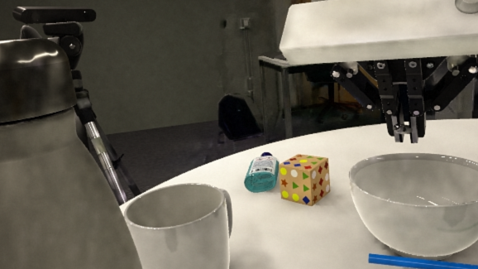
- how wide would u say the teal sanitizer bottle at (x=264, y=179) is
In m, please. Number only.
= 0.047
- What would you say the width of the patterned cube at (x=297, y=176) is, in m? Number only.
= 0.074
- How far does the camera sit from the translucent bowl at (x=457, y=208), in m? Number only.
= 0.353
